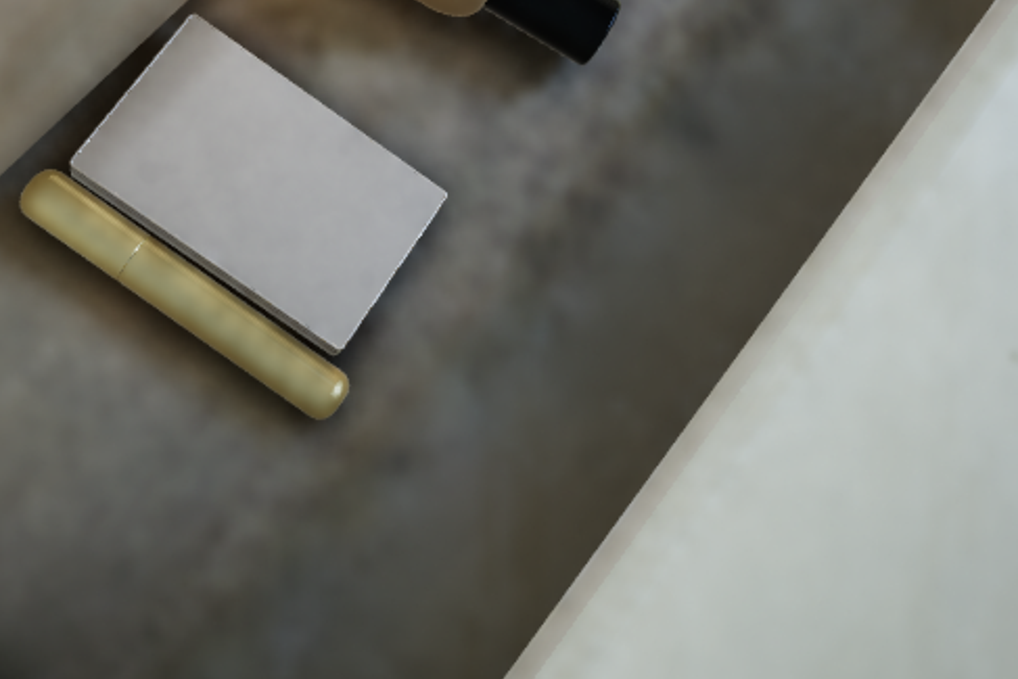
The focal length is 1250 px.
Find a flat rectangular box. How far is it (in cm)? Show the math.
Position in the image: (256, 226)
Edge pixels: (127, 91), (392, 276)
Apparent size = √((392 - 127)² + (276 - 91)²) = 323 px
True size ≈ 10.3 cm
Distance = focal length · true size / apparent size = 1250 · 10.3 / 323 = 39.9 cm
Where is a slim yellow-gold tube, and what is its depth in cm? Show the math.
Position in the image: (170, 278)
Edge pixels: (131, 256), (340, 404)
Apparent size = √((340 - 131)² + (404 - 256)²) = 256 px
True size ≈ 7.9 cm
Distance = focal length · true size / apparent size = 1250 · 7.9 / 256 = 38.6 cm
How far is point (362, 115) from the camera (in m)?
0.43
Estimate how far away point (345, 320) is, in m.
0.40
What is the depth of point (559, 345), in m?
0.43
